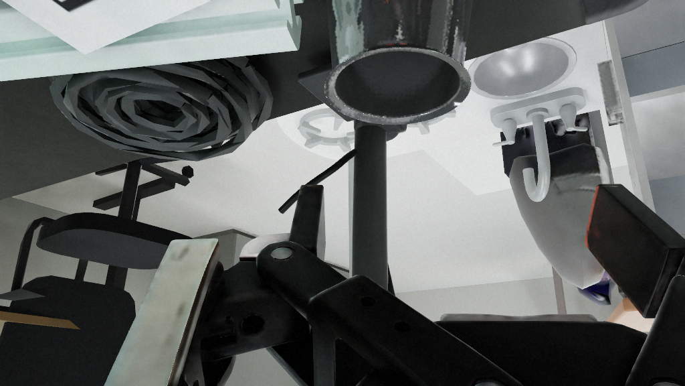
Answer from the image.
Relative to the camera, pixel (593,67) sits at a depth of 797 millimeters.
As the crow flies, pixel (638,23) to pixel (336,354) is 930 millimeters.
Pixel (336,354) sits 95 millimeters from the camera.
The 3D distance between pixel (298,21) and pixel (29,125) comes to 278 millimeters.
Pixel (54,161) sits 431 millimeters from the camera.
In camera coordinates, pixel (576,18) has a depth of 247 millimeters.
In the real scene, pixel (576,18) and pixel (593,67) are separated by 627 millimeters, point to point.
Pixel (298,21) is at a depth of 195 millimeters.
